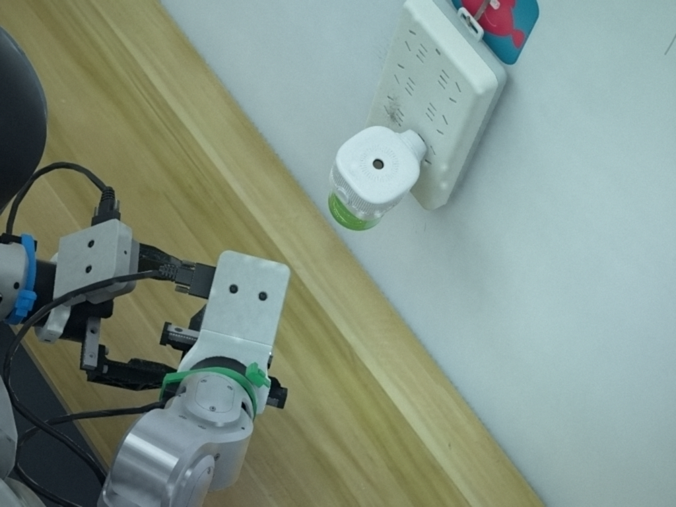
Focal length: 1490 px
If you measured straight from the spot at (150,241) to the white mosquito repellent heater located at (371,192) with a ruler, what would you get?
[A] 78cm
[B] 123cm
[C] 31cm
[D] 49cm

C

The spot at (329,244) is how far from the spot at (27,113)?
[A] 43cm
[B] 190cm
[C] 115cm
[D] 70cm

D

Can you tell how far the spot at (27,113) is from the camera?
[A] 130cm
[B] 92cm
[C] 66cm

C

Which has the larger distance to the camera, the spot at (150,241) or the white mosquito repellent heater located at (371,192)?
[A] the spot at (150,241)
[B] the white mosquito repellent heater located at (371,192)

A

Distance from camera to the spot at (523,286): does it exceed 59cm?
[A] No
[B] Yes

B

